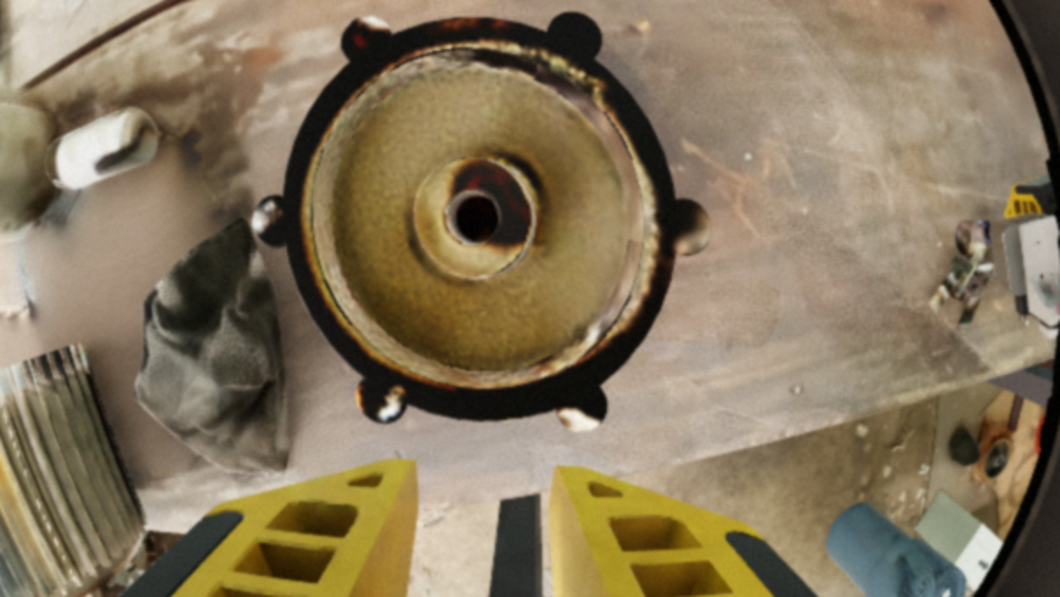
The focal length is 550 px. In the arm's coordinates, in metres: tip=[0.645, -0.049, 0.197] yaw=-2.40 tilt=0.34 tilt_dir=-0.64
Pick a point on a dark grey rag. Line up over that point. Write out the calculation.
Dark grey rag: pixel (200, 319)
Spot straight below the gripper: (510, 328)
Offset right in the picture ≈ -0.175 m
Offset up in the picture ≈ -0.004 m
Picture right, in the arm's axes = (cos(yaw), sin(yaw)) = (cos(-2.40), sin(-2.40)) = (-0.737, -0.675)
Picture up, in the arm's axes = (-sin(yaw), cos(yaw)) = (0.675, -0.737)
Move = offset right × picture right + offset up × picture up = -0.175 × (-0.737, -0.675) + (-0.004) × (0.675, -0.737) = (0.126, 0.121) m
Goal = tip + move = (0.645, -0.049) + (0.126, 0.121) = (0.771, 0.072) m
Length of the move = √(0.126² + 0.121²) = 0.175 m
Lined up to begin with (within 0.02 m)? 0.175 ≥ 0.02, so no
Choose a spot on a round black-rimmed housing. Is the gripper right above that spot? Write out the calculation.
Round black-rimmed housing: pixel (525, 219)
Spot straight below the gripper: (510, 328)
Offset right in the picture ≈ 0.005 m
Offset up in the picture ≈ 0.050 m
Picture right, in the arm's axes = (cos(yaw), sin(yaw)) = (cos(-2.40), sin(-2.40)) = (-0.737, -0.675)
Picture up, in the arm's axes = (-sin(yaw), cos(yaw)) = (0.675, -0.737)
Move = offset right × picture right + offset up × picture up = 0.005 × (-0.737, -0.675) + 0.050 × (0.675, -0.737) = (0.030, -0.040) m
Goal = tip + move = (0.645, -0.049) + (0.030, -0.040) = (0.675, -0.089) m
Length of the move = √(0.030² + (-0.040)²) = 0.050 m
Lined up (within 0.02 m)? 0.050 ≥ 0.02, so no
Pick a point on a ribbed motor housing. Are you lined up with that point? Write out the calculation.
Ribbed motor housing: pixel (11, 477)
Spot straight below the gripper: (510, 328)
Offset right in the picture ≈ -0.297 m
Offset up in the picture ≈ -0.092 m
Picture right, in the arm's axes = (cos(yaw), sin(yaw)) = (cos(-2.40), sin(-2.40)) = (-0.737, -0.675)
Picture up, in the arm's axes = (-sin(yaw), cos(yaw)) = (0.675, -0.737)
Move = offset right × picture right + offset up × picture up = -0.297 × (-0.737, -0.675) + (-0.092) × (0.675, -0.737) = (0.157, 0.268) m
Goal = tip + move = (0.645, -0.049) + (0.157, 0.268) = (0.802, 0.219) m
Length of the move = √(0.157² + 0.268²) = 0.311 m
Lined up (within 0.02 m)? 0.311 ≥ 0.02, so no
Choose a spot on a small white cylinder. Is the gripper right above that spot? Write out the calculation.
Small white cylinder: pixel (91, 144)
Spot straight below the gripper: (510, 328)
Offset right in the picture ≈ -0.281 m
Offset up in the picture ≈ 0.109 m
Picture right, in the arm's axes = (cos(yaw), sin(yaw)) = (cos(-2.40), sin(-2.40)) = (-0.737, -0.675)
Picture up, in the arm's axes = (-sin(yaw), cos(yaw)) = (0.675, -0.737)
Move = offset right × picture right + offset up × picture up = -0.281 × (-0.737, -0.675) + 0.109 × (0.675, -0.737) = (0.281, 0.109) m
Goal = tip + move = (0.645, -0.049) + (0.281, 0.109) = (0.926, 0.060) m
Length of the move = √(0.281² + 0.109²) = 0.301 m
Lined up (within 0.02 m)? 0.301 ≥ 0.02, so no
